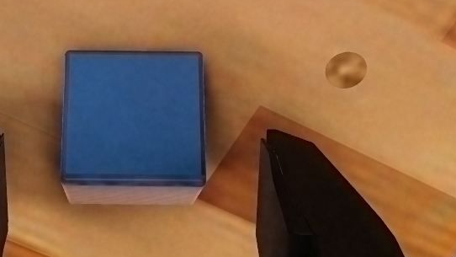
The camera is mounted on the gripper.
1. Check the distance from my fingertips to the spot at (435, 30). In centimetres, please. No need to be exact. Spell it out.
seven centimetres
